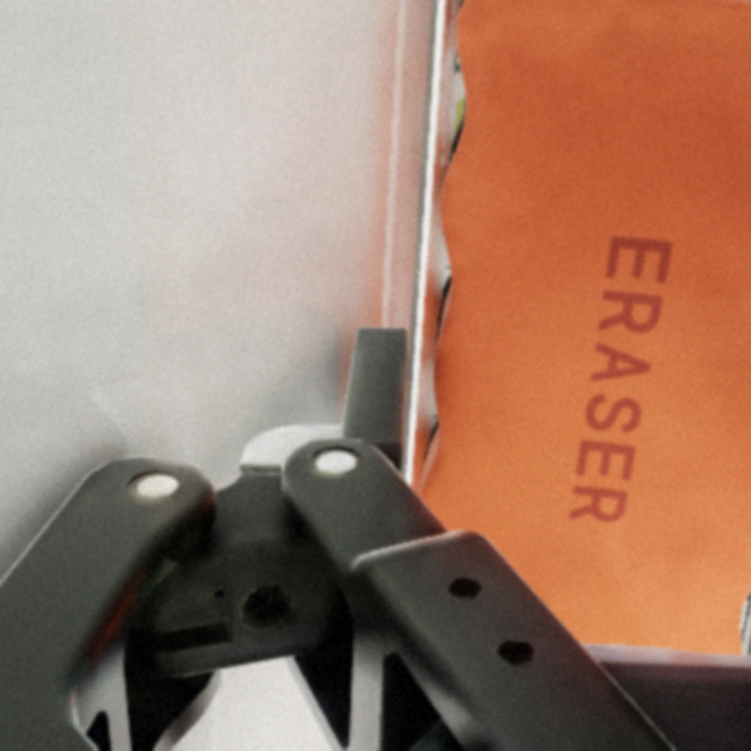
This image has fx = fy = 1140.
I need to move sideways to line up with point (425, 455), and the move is 1 in to the left.
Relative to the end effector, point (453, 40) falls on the left.
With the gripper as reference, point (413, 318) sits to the left.
